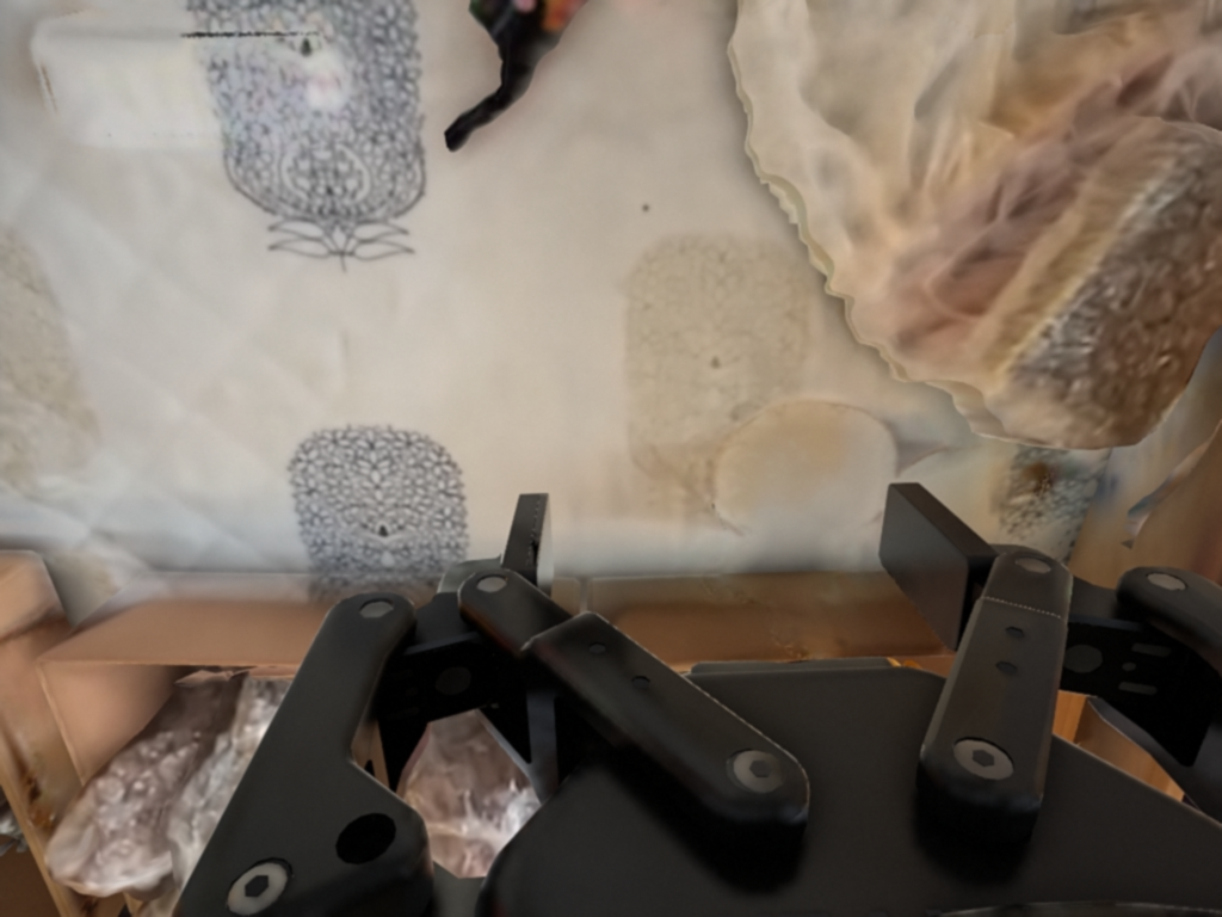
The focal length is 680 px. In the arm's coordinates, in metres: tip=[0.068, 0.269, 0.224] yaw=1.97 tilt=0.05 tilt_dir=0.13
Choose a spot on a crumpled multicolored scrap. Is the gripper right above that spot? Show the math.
Crumpled multicolored scrap: pixel (510, 19)
Going straight down, the gripper lands at: (663, 349)
Gap right in the picture ≈ -0.055 m
Gap up in the picture ≈ 0.124 m
Picture right, in the arm's axes = (cos(yaw), sin(yaw)) = (cos(1.97), sin(1.97)) = (-0.389, 0.921)
Picture up, in the arm's axes = (-sin(yaw), cos(yaw)) = (-0.921, -0.389)
Move = gap right × picture right + gap up × picture up = -0.055 × (-0.389, 0.921) + 0.124 × (-0.921, -0.389) = (-0.093, -0.099) m
Target = tip + move = (0.068, 0.269) + (-0.093, -0.099) = (-0.025, 0.170) m
Distance to move = √((-0.093)² + (-0.099)²) = 0.136 m
Lined up (within 0.02 m)? 0.136 ≥ 0.02, so no
